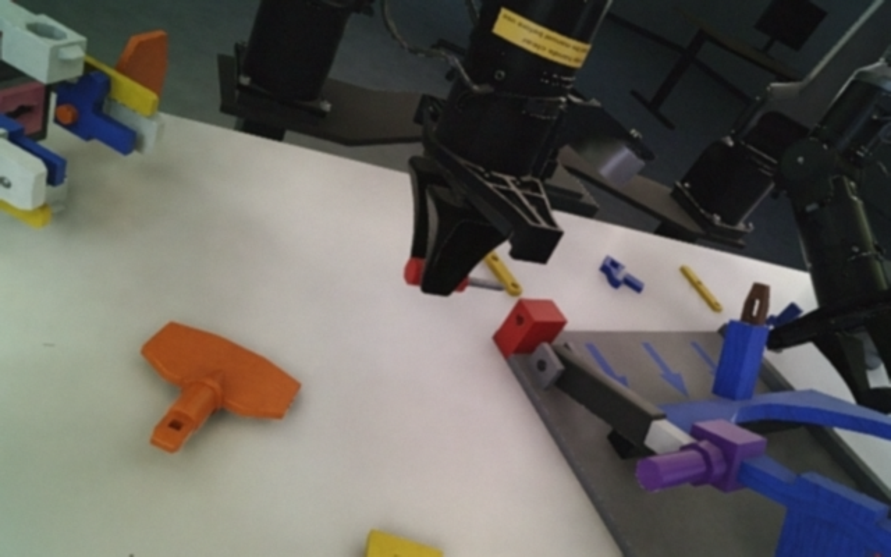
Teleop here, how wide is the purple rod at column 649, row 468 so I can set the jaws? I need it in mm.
17 millimetres
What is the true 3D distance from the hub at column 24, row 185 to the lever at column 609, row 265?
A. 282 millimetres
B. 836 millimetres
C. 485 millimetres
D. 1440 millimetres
C. 485 millimetres
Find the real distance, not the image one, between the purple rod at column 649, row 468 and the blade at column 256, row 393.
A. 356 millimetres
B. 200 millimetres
B. 200 millimetres
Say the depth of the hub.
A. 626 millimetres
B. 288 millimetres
B. 288 millimetres
